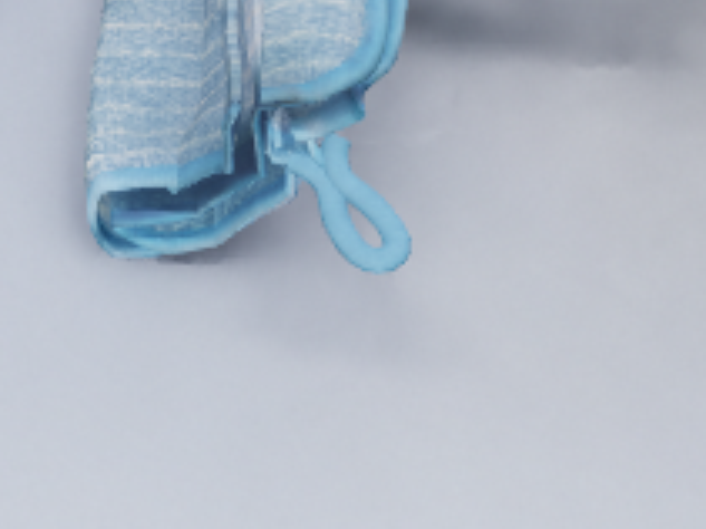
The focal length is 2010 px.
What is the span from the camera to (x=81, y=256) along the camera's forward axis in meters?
0.661

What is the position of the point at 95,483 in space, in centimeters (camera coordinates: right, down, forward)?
(-7.8, 6.7, 61.1)

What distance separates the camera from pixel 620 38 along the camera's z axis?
2.432 feet

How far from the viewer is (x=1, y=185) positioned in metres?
0.675

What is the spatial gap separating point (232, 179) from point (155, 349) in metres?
0.060

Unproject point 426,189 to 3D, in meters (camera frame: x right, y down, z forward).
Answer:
(0.025, -0.026, 0.691)

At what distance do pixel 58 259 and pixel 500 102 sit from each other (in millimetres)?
169

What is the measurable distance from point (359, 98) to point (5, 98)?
0.155 meters

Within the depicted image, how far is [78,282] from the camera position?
654 mm

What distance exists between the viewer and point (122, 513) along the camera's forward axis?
606 mm

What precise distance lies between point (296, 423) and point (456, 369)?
2.20 inches

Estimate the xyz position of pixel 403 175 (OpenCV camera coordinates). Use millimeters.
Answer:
(17, -30, 694)

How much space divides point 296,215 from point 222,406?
8.0cm

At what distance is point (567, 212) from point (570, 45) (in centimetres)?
7.7

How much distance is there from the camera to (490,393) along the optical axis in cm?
64.5

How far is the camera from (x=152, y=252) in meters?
0.659

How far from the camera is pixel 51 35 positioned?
2.352ft

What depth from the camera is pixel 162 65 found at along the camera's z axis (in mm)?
683
